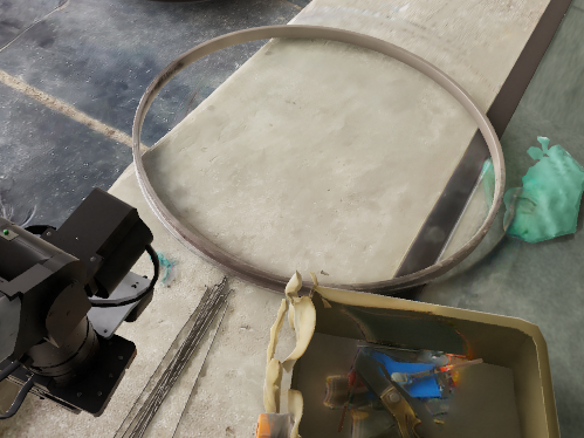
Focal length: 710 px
Distance of point (221, 348) relative to the pliers at (400, 416)?

22.5 centimeters

Distance of point (440, 330) relative to point (42, 56)?

90.4 centimeters

Distance of point (457, 250) relative to point (389, 432)?

30.5 centimeters

